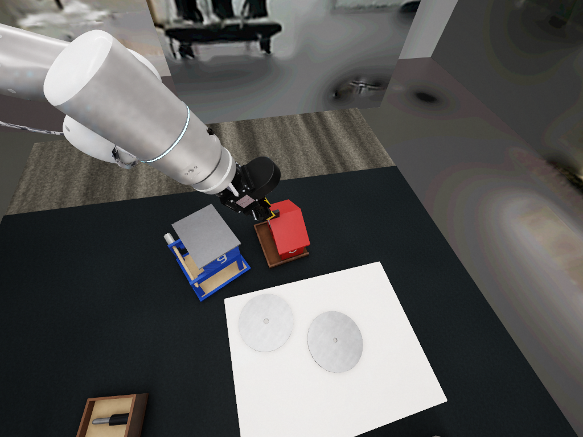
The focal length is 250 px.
What distance separates the pin seen at column 122, row 418 from the camera? Use a full sentence. Answer: Relative to the camera, the pin seen at column 122, row 418 sits at a depth of 50.5 centimetres.
Is the white box seen at column 396, row 355 nearer the camera than the surface at column 61, row 198, or is it the reverse? Use a full sentence. Answer: Of the white box seen at column 396, row 355 and the surface at column 61, row 198, the camera is closer to the white box seen at column 396, row 355.
How far do you reckon the white box seen at column 396, row 355 is from the pin seen at column 122, row 418? Use a full sentence. Answer: The segment joining the white box seen at column 396, row 355 and the pin seen at column 122, row 418 has a length of 56.5 centimetres.
Tell me the distance between the camera and the house seen at column 280, row 237. Use a full sentence. Answer: The house seen at column 280, row 237 sits 64.9 centimetres from the camera.
Is the surface at column 97, row 78 or the disc seen at column 343, row 328 the nearer one? Use a full sentence. Answer: Of the two, the surface at column 97, row 78 and the disc seen at column 343, row 328, the one nearest the camera is the surface at column 97, row 78.
What distance separates the surface at column 229, row 169 from the camera? Use a full sentence. Answer: In this image, the depth of the surface at column 229, row 169 is roughly 41.8 centimetres.
So how far is the disc seen at column 343, row 328 from the house seen at column 280, row 237? Use a full sentence. Answer: The real-world distance between the disc seen at column 343, row 328 and the house seen at column 280, row 237 is approximately 26.1 centimetres.
